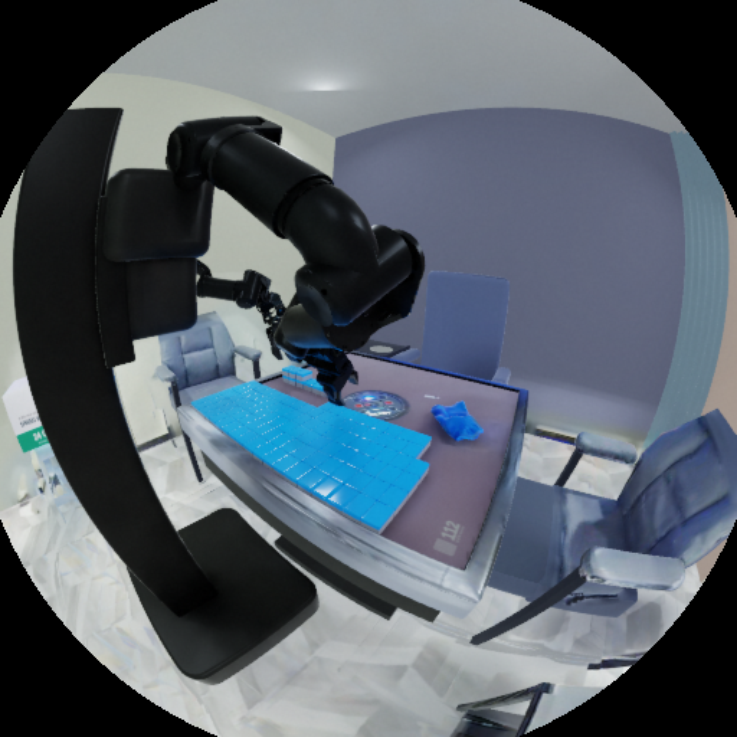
The range from the camera to the blue cloth at <454, 419> is 666 mm.
The spot at <249, 399> sits deeper in the scene than the spot at <197, 163>, by 565 mm.
The camera sees the spot at <386, 300> at a depth of 374 mm.
Along the optical axis, the spot at <233, 517> is offset behind the spot at <314, 595> by 260 mm.
